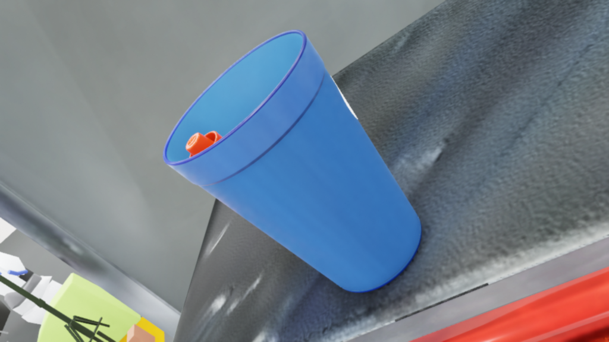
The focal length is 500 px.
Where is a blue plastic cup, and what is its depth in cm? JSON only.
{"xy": [336, 177], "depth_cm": 21.5}
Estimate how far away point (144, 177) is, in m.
0.701
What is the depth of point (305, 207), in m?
0.216
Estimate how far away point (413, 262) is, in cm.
25.5
